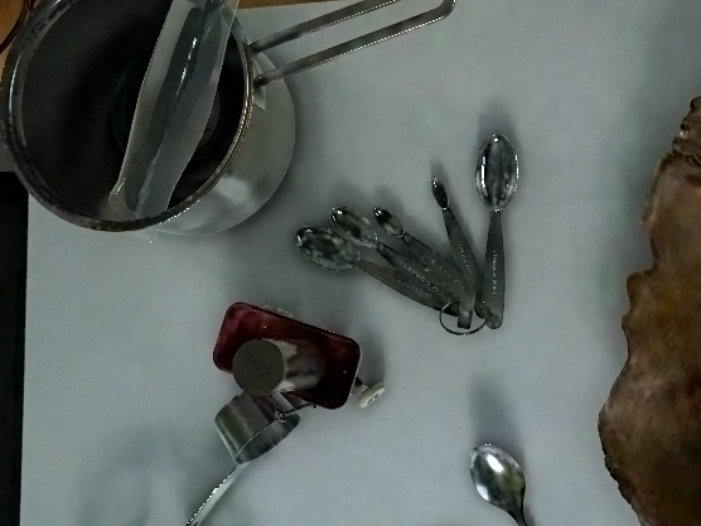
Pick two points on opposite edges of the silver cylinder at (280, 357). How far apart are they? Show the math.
Actual span ≈ 3.1 cm
Edge pixels: (280, 339), (280, 392)
Apparent span = 392 - 339 = 53 px
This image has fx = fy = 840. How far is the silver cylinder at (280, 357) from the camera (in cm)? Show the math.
Depth = focal length · actual span / apparent span = 840 · 3.1 / 53 = 49.1 cm
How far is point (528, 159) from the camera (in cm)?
57.7
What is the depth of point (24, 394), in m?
0.63
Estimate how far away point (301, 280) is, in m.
0.60
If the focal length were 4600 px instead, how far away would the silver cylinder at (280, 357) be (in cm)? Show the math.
Depth = focal length · actual span / apparent span = 4600 · 3.1 / 53 = 269.1 cm
